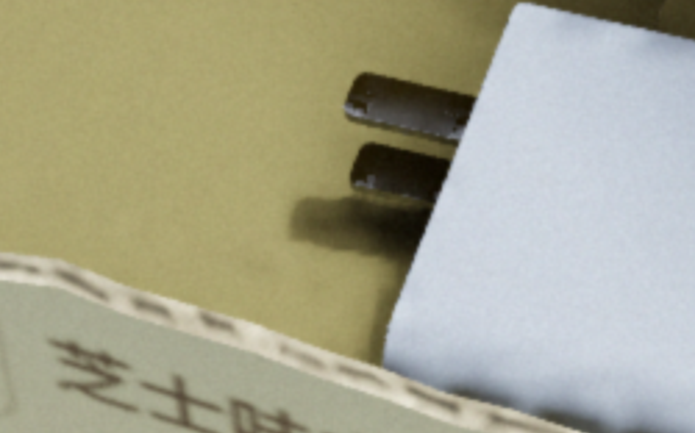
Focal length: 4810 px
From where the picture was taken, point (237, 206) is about 21.7 in away.
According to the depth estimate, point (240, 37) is 22.2 in from the camera.
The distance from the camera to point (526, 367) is 19.7 in.
